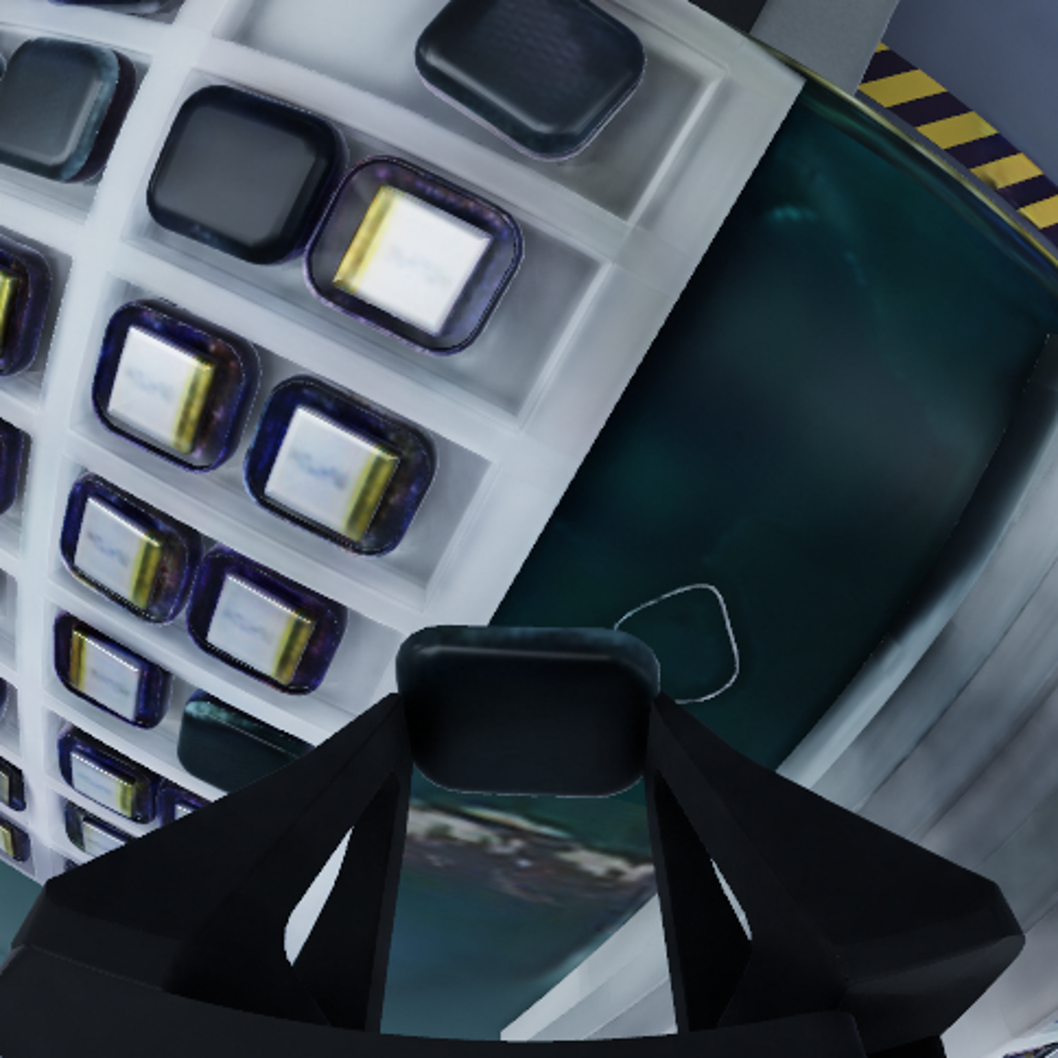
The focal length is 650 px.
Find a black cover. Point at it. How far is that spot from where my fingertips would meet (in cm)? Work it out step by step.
Where the fingertips would meet: pixel (526, 720), depth ≈ 11.6 cm
Black cover: pixel (473, 722), depth ≈ 10.9 cm
Forward = object depth - fingertip depth = 10.9 - 11.6 = -0.7 cm
Right of the fingertips ≈ -0.9 cm
Down from the fingertips ≈ -0.1 cm
Total distance = √(forward² + right² + down²) = √((-0.7)² + (-0.9)² + (-0.1)²) = 1.1 cm
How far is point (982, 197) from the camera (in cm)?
14.6
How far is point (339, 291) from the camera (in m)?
0.140
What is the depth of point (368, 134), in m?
0.123
